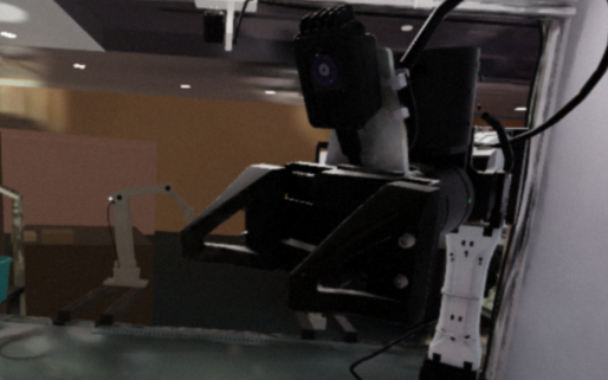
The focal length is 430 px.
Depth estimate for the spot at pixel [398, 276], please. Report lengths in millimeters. Looks like 205 millimetres.
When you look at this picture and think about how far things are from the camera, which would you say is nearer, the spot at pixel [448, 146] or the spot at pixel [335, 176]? That would be the spot at pixel [335, 176].
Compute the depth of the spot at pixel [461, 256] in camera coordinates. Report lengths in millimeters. 598 millimetres from the camera.
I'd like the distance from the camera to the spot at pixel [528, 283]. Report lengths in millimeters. Roughly 880 millimetres.
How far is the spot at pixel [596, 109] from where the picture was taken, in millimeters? Maybe 800 millimetres.
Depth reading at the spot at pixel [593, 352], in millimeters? Somewhere near 710 millimetres.
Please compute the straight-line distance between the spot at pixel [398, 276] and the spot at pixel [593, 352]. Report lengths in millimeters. 679 millimetres or so.
